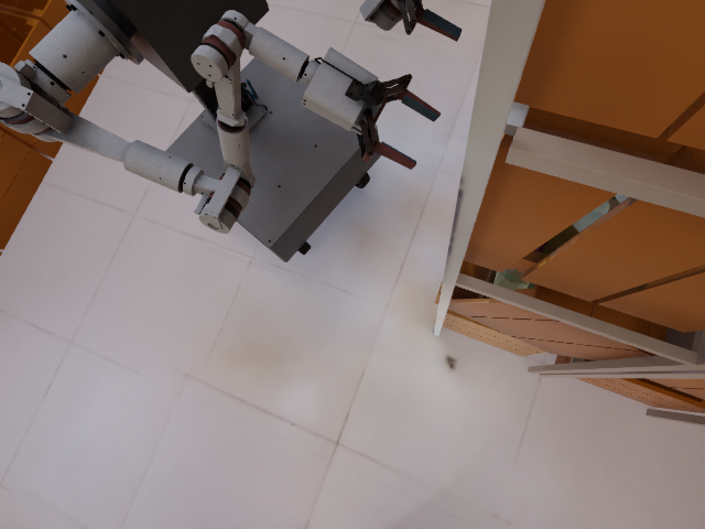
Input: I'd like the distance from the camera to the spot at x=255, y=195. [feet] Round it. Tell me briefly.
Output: Depth: 5 ft.
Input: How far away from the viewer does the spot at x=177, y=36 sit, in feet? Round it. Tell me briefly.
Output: It's about 3 ft away.
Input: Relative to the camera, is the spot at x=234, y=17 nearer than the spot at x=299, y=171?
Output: yes
